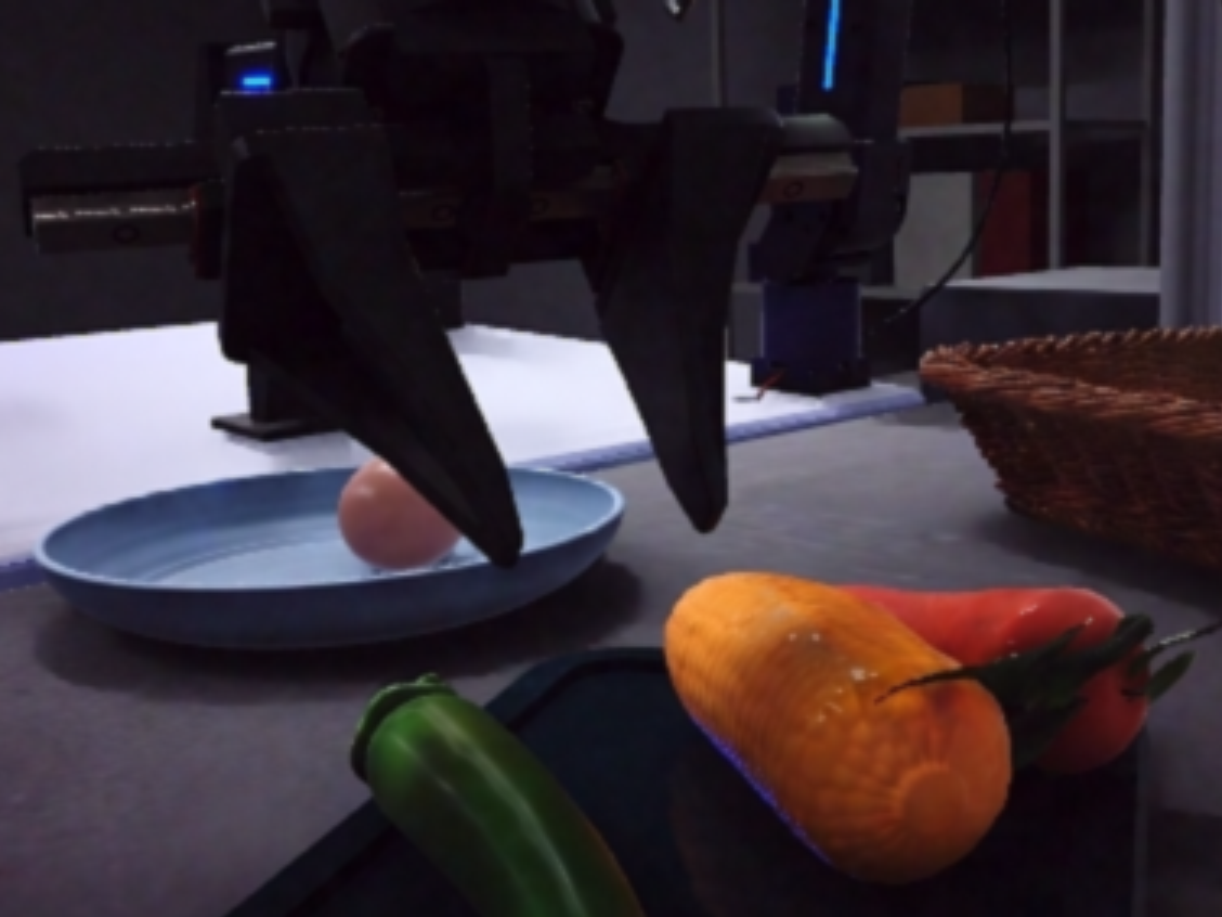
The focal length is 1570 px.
Query: How wide is the yellow-orange vegetable from the gripper's point of view (inches)? Leave out the unit.
Result: 1.8
Query: Quick one: depth of the green pepper (inches)? Leave out the unit.
Result: 11.5
Query: The red carrot @ (1093, 671) to the green pepper @ (463, 778), how far (inches)? Leave out the unit.
Result: 5.0
